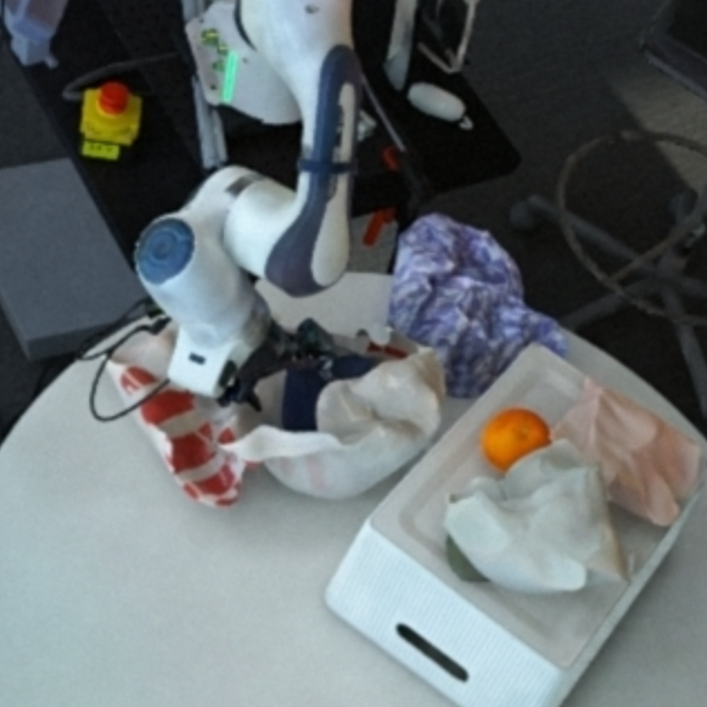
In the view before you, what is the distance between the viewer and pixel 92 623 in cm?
181.0

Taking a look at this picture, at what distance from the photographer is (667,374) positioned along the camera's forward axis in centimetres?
318.5

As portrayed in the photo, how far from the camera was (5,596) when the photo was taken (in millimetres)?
1809

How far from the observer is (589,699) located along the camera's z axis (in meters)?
1.88

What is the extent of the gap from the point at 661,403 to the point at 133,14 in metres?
0.93

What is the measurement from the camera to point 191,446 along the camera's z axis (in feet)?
6.41

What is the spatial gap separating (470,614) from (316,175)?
1.590 ft

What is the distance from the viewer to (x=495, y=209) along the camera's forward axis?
11.012ft

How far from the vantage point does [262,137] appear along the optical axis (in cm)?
228.7

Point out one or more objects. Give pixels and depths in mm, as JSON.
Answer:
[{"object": "light grey cloth", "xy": [564, 506], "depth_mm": 1705}, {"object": "pink cloth", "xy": [627, 435], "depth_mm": 1854}, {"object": "stop switch", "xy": [112, 110], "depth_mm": 2170}, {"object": "orange fruit", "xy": [502, 441], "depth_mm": 1812}]

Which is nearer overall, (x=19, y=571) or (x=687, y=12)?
(x=19, y=571)

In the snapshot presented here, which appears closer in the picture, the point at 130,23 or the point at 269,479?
the point at 269,479

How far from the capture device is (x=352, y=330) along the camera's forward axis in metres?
2.13

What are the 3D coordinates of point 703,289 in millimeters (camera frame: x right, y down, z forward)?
(679, -124, 3169)

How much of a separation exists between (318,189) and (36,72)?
2.505 ft

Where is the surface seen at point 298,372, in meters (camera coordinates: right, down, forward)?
(-0.064, 0.022, 1.966)

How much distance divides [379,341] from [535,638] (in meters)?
0.48

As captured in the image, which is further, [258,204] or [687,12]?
[687,12]
